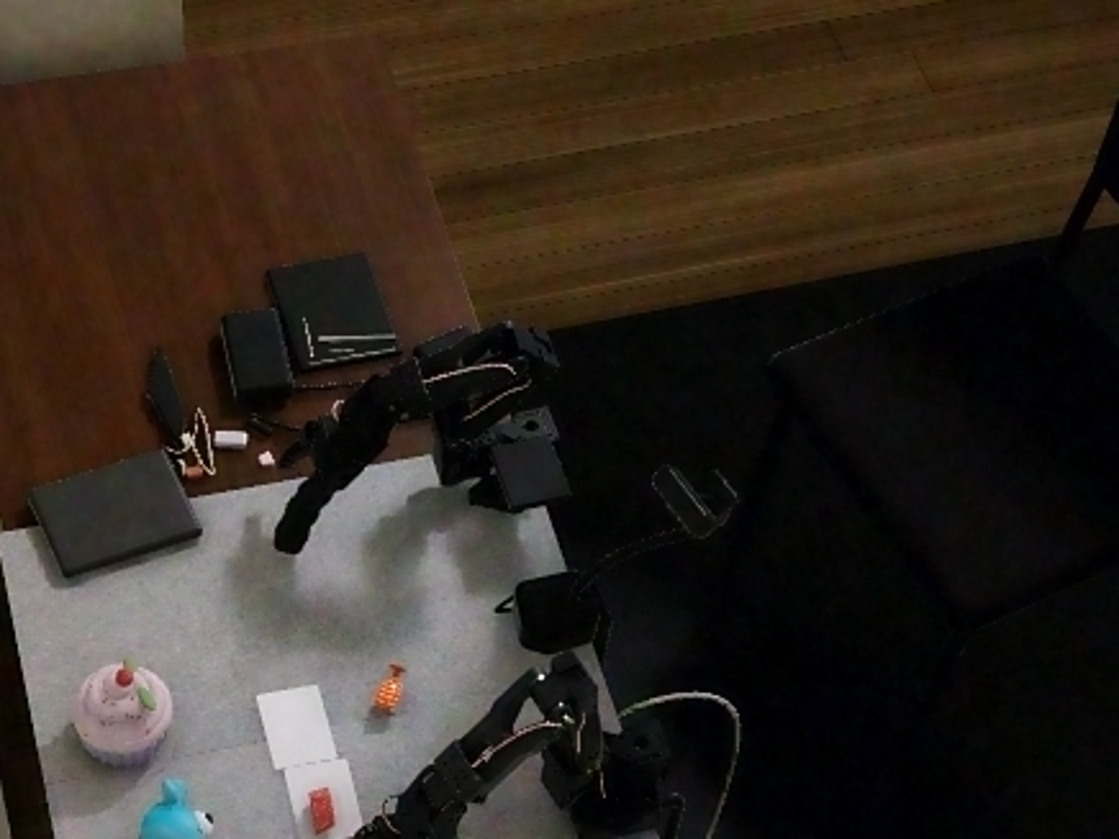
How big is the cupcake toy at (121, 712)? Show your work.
Real size: about 9.8 cm
Opposite edges: (87, 678), (158, 750)
Size in pixels = sqrt((158 - 87)^2 + (750 - 678)^2) = 101 px
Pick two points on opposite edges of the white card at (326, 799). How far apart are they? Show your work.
Real size: about 6.3 cm
Opposite edges: (292, 808), (356, 793)
Size in pixels = sqrt((356 - 292)^2 + (808 - 793)^2) = 66 px
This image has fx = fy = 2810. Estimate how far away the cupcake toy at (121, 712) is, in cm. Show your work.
Distance from the camera = focal length * real size / size in pixels = 2810 * 9.8 / 101 = 272.7 cm
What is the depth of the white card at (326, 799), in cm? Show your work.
Distance from the camera = focal length * real size / size in pixels = 2810 * 6.3 / 66 = 268.2 cm
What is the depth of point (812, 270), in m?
4.098
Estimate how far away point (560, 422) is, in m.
3.894
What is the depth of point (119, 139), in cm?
316.0
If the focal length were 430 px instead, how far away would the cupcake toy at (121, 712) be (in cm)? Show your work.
Distance from the camera = focal length * real size / size in pixels = 430 * 9.8 / 101 = 41.7 cm
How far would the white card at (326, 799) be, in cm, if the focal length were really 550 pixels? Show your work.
Distance from the camera = focal length * real size / size in pixels = 550 * 6.3 / 66 = 52.5 cm
